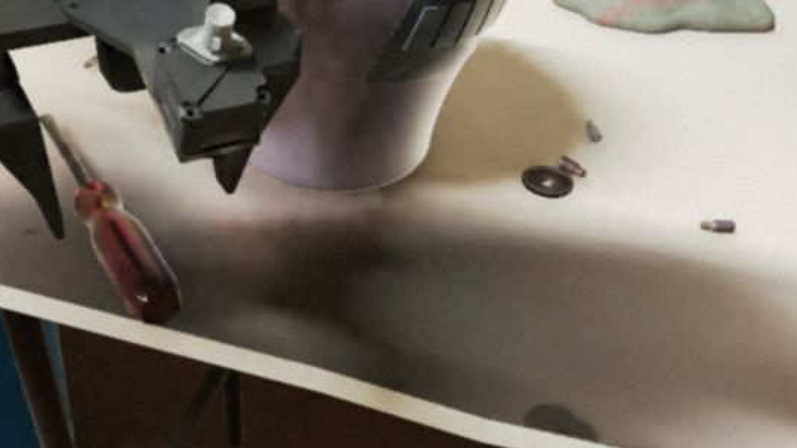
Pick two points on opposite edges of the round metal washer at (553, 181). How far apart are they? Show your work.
Real size ≈ 3.1 cm
Edges: (522, 181), (573, 181)
Apparent size = 573 − 522 = 51 px
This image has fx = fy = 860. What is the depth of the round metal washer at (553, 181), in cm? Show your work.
Distance = focal length × real size ÷ apparent size = 860 × 3.1 ÷ 51 = 52.3 cm
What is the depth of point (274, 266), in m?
0.441
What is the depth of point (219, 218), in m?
0.467
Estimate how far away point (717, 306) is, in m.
0.441
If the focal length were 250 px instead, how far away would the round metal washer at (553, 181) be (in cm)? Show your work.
Distance = focal length × real size ÷ apparent size = 250 × 3.1 ÷ 51 = 15.2 cm
